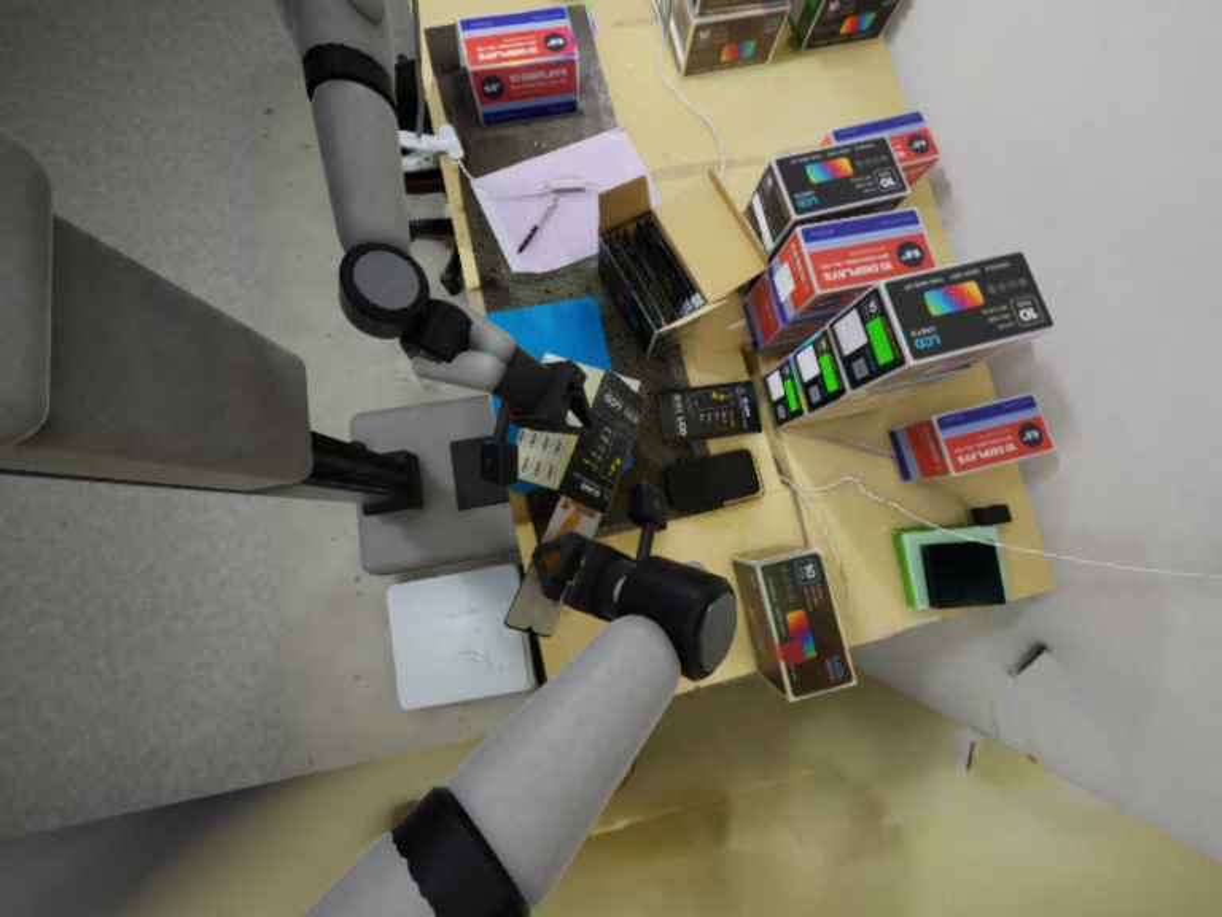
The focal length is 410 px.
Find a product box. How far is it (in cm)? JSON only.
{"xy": [732, 50], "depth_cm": 75.7}
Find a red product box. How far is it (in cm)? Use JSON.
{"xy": [508, 64], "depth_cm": 65.5}
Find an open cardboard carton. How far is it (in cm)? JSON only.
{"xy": [724, 257], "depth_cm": 60.8}
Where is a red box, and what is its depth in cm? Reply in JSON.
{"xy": [922, 441], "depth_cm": 63.8}
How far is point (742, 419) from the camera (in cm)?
68.0
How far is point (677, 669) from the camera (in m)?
0.227
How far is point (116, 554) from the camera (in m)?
1.279
